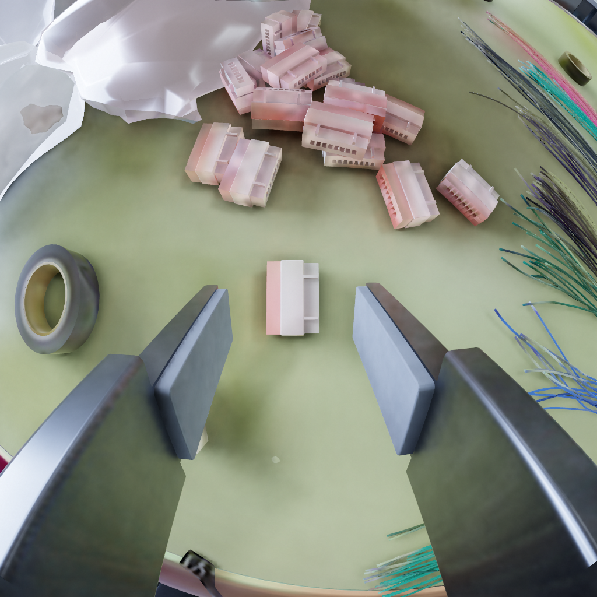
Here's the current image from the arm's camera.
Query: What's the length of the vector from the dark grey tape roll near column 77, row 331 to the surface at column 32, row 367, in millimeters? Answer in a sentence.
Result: A straight line from the dark grey tape roll near column 77, row 331 to the surface at column 32, row 367 would be 61 millimeters long.
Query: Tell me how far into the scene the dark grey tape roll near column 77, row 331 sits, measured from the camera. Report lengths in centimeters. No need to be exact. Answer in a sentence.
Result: The range from the camera to the dark grey tape roll near column 77, row 331 is 12 centimeters.
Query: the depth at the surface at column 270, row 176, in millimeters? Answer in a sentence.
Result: The z-distance from the camera to the surface at column 270, row 176 is 127 millimeters.
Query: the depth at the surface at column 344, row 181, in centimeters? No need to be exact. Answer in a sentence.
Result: Measured from the camera, the surface at column 344, row 181 is 14 centimeters away.
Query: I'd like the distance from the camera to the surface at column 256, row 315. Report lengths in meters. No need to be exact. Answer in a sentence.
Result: The distance from the camera to the surface at column 256, row 315 is 0.13 meters.
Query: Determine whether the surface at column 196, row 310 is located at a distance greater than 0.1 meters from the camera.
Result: No.
